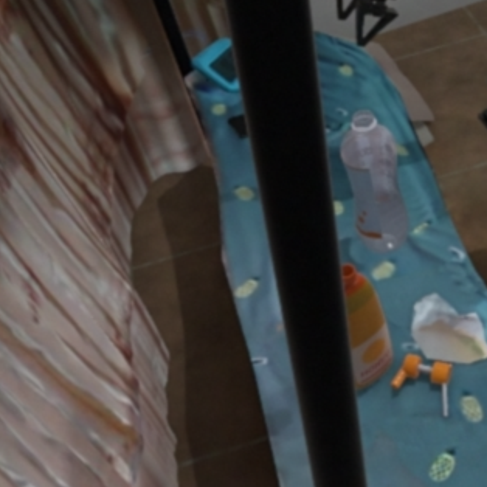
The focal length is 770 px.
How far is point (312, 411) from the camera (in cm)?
41.9
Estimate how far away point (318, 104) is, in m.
0.319
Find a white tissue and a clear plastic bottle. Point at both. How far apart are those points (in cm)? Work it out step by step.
White tissue: at (455, 338), depth ≈ 115.9 cm
Clear plastic bottle: at (390, 230), depth ≈ 125.6 cm
Offset in the image plane ≈ 18.8 cm
Depth offset = 125.6 - 115.9 = 9.7 cm
Straight-line distance = √(offset in the image plane² + depth offset²) = √(18.8² + 9.7²) = 21.2 cm
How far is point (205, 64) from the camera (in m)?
1.755
